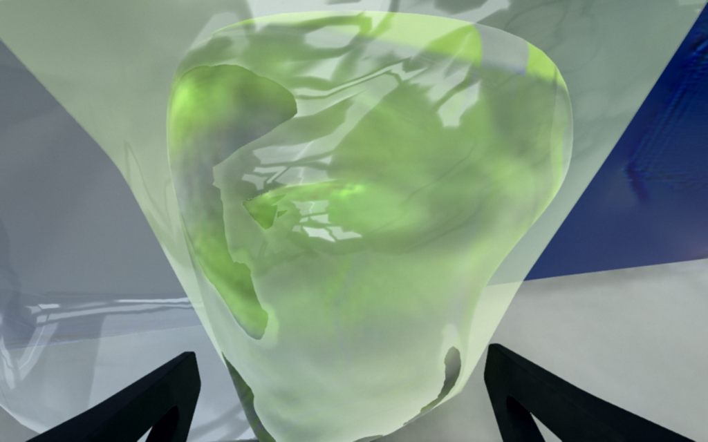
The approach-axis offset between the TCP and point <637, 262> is eight centimetres.
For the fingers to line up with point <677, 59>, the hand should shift eleven centimetres to the right.
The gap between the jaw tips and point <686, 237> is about nineteen centimetres.
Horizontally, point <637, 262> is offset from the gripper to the right.
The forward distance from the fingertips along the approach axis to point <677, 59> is four centimetres.
